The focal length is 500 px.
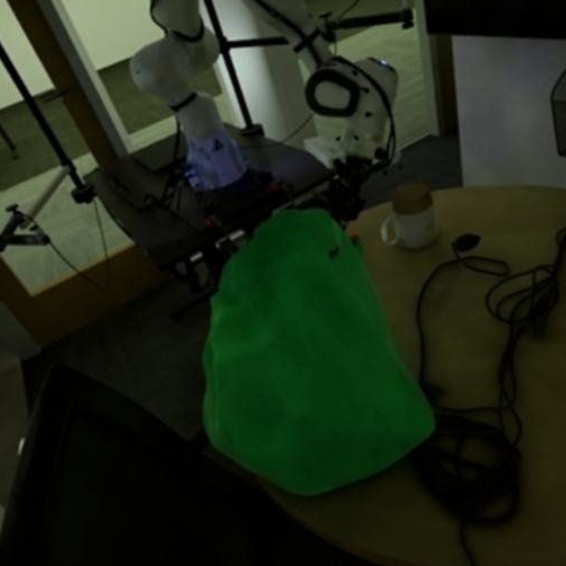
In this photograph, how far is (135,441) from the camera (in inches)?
31.61

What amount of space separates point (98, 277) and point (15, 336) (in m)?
0.47

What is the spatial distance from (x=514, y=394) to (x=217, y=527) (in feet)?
1.76

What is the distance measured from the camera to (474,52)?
1391 mm

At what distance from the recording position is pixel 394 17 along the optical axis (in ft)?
3.92

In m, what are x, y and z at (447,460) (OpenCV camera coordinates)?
(0.226, 0.245, 0.674)

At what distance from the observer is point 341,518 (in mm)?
655

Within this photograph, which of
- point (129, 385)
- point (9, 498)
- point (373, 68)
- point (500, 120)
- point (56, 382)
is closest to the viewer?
point (9, 498)

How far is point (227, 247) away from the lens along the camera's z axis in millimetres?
1378

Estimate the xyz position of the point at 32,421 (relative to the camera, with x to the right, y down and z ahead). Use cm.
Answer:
(-32.8, 18.2, 66.7)

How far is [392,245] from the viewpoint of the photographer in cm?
107.8

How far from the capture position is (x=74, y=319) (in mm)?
2572

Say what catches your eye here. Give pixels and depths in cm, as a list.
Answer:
- green bag (290, 409): 56.1 cm
- mug (412, 220): 103.7 cm
- black cables (545, 318): 79.2 cm

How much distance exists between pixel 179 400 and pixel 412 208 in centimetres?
133.1

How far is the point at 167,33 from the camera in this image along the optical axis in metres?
1.27

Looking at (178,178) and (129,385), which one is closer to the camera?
(178,178)

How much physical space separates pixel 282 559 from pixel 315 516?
0.29 m

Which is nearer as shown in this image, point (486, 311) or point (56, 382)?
point (56, 382)
